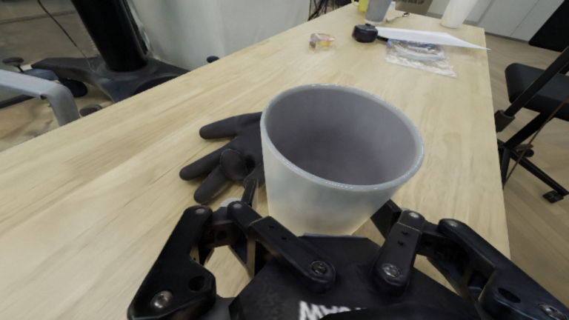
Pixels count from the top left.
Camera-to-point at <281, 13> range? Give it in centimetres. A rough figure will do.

155

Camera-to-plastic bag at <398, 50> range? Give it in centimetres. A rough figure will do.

52

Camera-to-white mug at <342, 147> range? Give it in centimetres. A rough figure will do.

16

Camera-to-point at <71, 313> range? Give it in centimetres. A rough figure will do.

15

